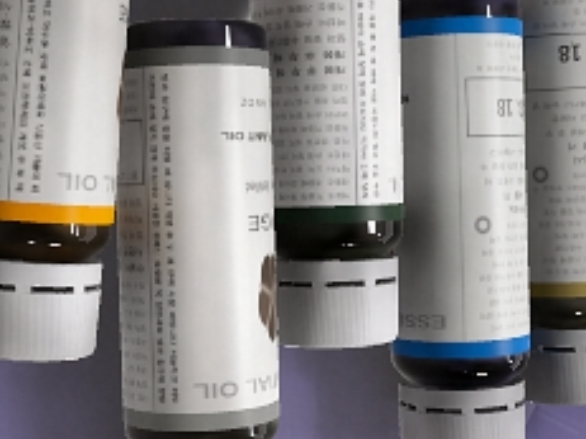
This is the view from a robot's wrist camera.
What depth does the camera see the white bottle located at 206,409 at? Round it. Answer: I'd say 0.18 meters.
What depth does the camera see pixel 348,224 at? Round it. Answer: I'd say 0.19 meters.
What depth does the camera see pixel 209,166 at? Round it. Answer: I'd say 0.18 meters.
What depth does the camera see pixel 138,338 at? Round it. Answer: I'd say 0.19 meters.
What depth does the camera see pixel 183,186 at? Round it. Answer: I'd say 0.18 meters.
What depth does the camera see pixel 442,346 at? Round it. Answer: I'd say 0.21 meters.
